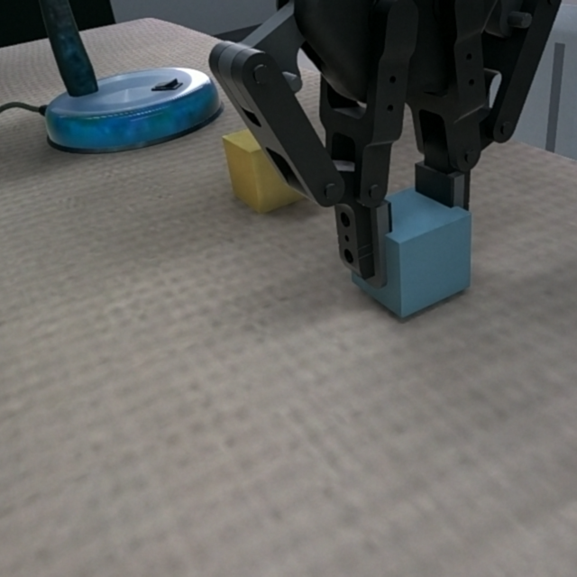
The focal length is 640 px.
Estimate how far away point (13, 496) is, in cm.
20.3
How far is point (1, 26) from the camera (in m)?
1.768
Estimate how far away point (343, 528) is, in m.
0.179
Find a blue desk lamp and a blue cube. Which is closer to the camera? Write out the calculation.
Blue desk lamp: at (126, 124), depth ~ 45.6 cm
Blue cube: at (417, 233), depth ~ 23.7 cm
Depths: 23.7 < 45.6
Closer: blue cube
